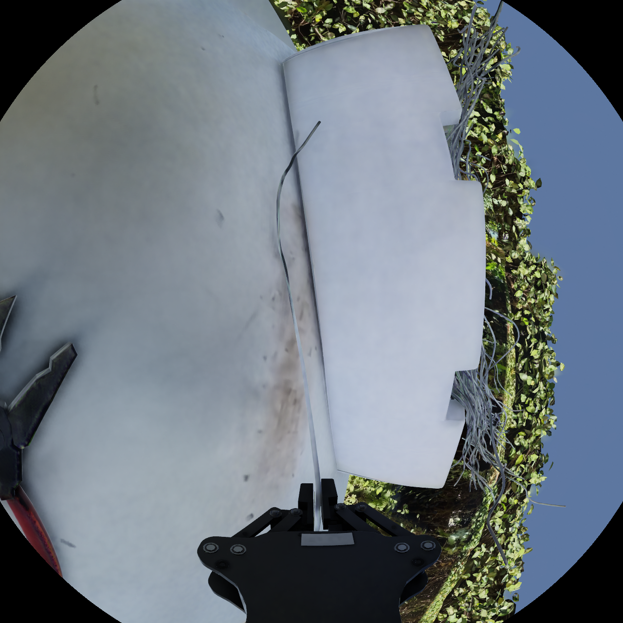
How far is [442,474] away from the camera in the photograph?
0.295 meters

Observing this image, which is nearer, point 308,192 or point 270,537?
point 270,537

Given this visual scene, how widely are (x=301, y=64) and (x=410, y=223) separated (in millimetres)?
252

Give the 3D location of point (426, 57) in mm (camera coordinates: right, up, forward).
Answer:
(128, 285, 156)

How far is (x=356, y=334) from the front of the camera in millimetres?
292

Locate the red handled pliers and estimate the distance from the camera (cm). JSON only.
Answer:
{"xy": [39, 390], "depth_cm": 5.1}

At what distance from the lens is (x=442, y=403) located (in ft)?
0.882

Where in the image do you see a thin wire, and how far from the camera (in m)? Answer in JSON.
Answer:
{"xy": [299, 343], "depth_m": 0.196}

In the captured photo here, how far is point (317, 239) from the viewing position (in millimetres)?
278

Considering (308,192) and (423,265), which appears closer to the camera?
(423,265)

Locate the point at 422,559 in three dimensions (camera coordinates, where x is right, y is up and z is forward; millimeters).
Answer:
(39, -86, 51)

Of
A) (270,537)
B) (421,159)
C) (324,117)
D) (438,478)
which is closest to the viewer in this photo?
(270,537)

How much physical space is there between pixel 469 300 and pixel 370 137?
20.1 cm

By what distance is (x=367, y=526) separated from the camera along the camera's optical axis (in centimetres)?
7.9

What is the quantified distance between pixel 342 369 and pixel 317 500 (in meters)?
0.210

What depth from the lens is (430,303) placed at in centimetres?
24.7

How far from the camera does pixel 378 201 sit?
237 mm

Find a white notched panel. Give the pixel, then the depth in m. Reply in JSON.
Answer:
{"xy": [373, 108], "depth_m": 0.204}

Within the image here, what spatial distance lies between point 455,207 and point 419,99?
128mm

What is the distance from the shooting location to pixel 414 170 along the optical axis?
0.212 meters
